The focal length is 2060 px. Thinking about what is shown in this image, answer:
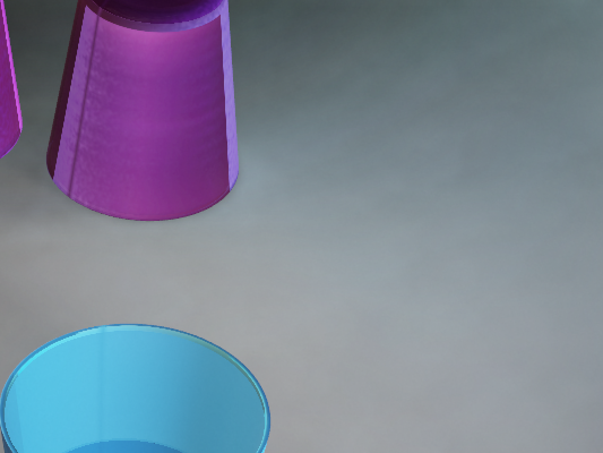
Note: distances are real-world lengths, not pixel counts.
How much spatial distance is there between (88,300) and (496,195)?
0.576 feet

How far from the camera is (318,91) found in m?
0.862

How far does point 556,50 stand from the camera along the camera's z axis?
90.7 cm

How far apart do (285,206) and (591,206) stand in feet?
0.401

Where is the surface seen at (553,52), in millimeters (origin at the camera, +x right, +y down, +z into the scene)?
(111, -76, 906)

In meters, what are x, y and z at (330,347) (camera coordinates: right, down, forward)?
(0.010, 0.043, 0.732)

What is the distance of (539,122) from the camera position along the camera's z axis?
0.860 m

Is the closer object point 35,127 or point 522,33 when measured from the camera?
point 35,127

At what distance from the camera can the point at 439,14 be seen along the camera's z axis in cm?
92.2

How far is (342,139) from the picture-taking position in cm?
83.6

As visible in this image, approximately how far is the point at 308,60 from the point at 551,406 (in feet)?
0.740

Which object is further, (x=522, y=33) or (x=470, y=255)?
(x=522, y=33)

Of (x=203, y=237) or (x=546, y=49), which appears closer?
(x=203, y=237)

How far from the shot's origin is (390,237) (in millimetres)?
787

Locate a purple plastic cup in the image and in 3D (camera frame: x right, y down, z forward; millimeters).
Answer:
(125, 104), at (-65, -44, 755)

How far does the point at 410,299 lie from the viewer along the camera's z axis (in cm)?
75.8

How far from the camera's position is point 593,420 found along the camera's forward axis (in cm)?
71.5

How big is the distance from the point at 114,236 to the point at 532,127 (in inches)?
7.56
